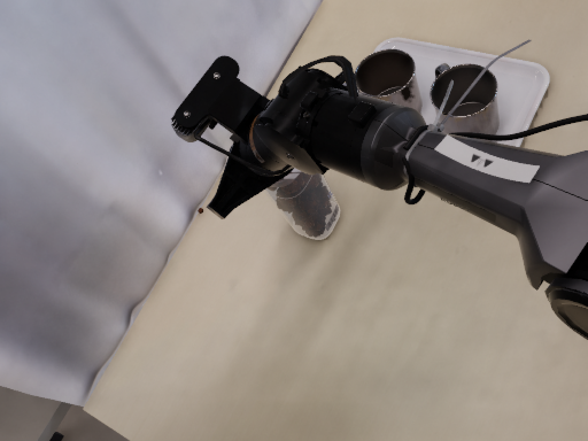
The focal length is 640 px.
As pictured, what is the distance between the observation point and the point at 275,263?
2.893ft

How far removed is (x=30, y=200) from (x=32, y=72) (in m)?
0.142

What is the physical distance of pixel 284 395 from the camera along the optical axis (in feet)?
2.597

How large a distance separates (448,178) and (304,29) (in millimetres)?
762

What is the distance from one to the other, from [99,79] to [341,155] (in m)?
0.437

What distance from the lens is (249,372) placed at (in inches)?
32.31

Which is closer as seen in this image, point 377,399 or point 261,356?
point 377,399

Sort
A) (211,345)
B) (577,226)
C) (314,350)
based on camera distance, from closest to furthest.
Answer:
(577,226) < (314,350) < (211,345)

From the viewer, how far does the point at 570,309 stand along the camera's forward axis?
328 mm

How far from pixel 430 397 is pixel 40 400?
1.781ft

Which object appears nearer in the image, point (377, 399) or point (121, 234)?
point (377, 399)

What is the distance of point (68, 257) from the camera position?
2.637 feet

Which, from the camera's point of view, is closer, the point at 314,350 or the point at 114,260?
the point at 314,350

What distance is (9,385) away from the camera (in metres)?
0.772

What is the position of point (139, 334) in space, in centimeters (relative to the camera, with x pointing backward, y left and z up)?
(-90.2, 21.6, -16.0)

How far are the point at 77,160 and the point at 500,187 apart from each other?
0.557 m

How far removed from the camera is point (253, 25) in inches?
38.00

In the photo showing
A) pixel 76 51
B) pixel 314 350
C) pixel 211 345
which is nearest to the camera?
pixel 76 51

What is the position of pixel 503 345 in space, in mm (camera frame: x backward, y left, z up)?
(-733, -239, -142)

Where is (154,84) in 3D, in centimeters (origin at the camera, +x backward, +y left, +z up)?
(-83.6, 18.1, 17.7)

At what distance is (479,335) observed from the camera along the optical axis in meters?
0.746

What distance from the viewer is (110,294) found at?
0.888 metres

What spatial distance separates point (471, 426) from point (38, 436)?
57.6cm
